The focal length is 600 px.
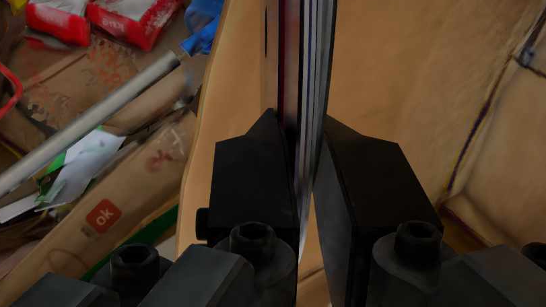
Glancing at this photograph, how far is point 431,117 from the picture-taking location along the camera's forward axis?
0.48 m

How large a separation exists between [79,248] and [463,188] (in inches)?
18.87

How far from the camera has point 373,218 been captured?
0.08 meters

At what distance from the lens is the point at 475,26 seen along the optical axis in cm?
42.0

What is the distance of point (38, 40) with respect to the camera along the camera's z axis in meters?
0.92

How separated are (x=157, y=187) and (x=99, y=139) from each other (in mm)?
117

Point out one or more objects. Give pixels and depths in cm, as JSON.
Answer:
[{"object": "long grey rod", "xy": [11, 180], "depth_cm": 65.1}, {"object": "small red-white boxes", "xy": [68, 12], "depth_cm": 85.5}]

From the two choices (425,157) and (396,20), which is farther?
(425,157)

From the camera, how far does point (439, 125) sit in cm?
50.9

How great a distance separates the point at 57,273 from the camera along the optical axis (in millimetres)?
760

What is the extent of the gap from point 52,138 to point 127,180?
0.15 m

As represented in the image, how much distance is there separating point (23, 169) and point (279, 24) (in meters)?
0.61

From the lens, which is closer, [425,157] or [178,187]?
[425,157]

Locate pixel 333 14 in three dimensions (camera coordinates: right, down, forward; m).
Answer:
(0.009, -0.021, 0.089)

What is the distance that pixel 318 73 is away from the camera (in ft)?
0.29

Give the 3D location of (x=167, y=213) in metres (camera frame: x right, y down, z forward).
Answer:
(-0.137, 0.078, 0.778)

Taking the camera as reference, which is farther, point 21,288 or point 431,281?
point 21,288

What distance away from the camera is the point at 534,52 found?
0.52 meters
